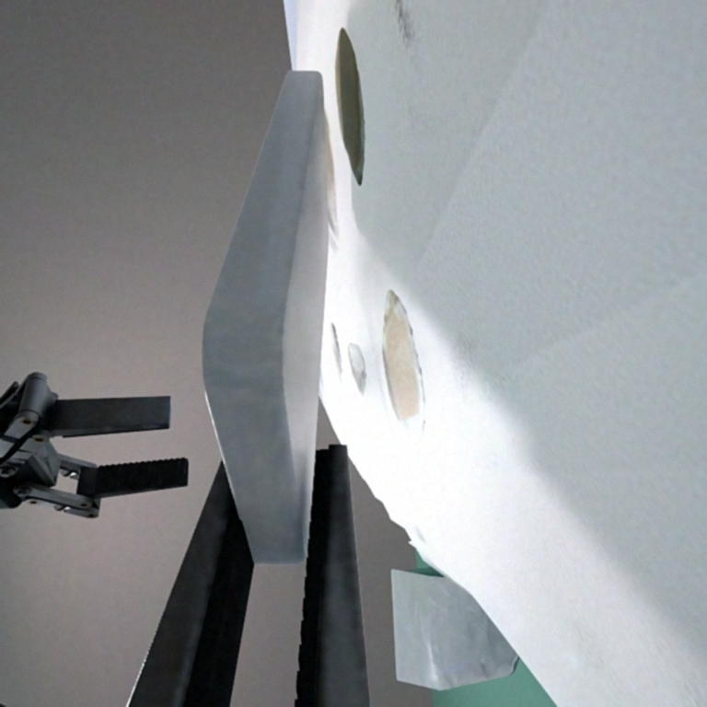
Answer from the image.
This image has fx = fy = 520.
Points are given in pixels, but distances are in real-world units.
Measured point to point, pixel [522, 105] and pixel [399, 298] are 10cm apart.
The camera depth at pixel [522, 105] is 8cm.
Measured from the camera, pixel [534, 343] is 9cm away.
The distance between the lens and pixel [399, 298] is 18cm.
The estimated depth of pixel [41, 493] from the camera is 36cm.
Pixel [604, 444] sits 8cm from the camera.
The straight-line distance between pixel [622, 487] and pixel [534, 343] is 3cm.
